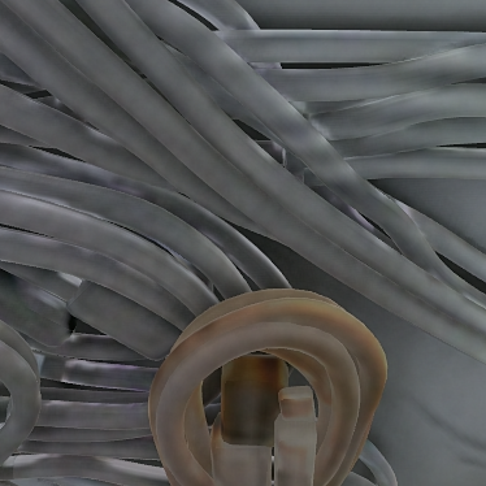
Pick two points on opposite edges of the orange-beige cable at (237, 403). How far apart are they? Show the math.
Real size ≈ 2.8 cm
Opposite edges: (148, 403), (379, 403)
Size in pixels = 379 - 148 = 231 px
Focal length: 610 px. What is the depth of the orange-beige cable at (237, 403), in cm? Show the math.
Depth = focal length × real size / size in pixels = 610 × 2.8 / 231 = 7.4 cm
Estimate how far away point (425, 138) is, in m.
0.070
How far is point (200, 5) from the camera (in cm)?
6.6
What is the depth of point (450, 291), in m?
0.083
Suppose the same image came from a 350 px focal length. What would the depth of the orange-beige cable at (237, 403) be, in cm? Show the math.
Depth = focal length × real size / size in pixels = 350 × 2.8 / 231 = 4.2 cm
